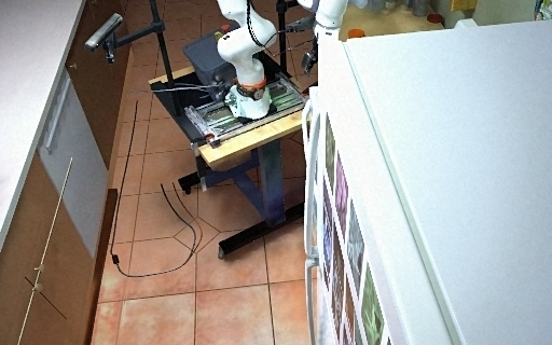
Query: What's the depth of point (x=72, y=171) in this frame?
[A] 4.06 m [B] 2.35 m
Result: [B]
Query: Is point (x=195, y=332) nearer to the camera than point (x=88, y=105), or the other way round?
[A] point (x=88, y=105) [B] point (x=195, y=332)
Result: [B]
Query: Let me know the depth of point (x=422, y=5).
[A] 2.44 m [B] 4.07 m [C] 1.46 m [D] 6.79 m
Result: [A]
